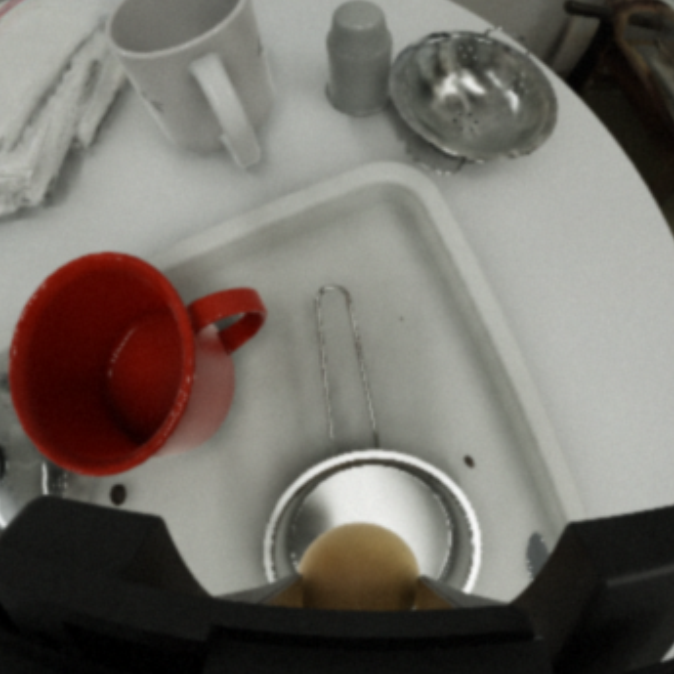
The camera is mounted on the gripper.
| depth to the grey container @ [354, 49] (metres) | 0.221 |
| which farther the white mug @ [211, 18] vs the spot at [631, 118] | spot at [631, 118] |
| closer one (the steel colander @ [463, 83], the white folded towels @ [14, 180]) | white folded towels |
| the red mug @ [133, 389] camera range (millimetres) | 242 |
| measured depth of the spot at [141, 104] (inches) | 11.3 |
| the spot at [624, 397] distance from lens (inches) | 9.2 |
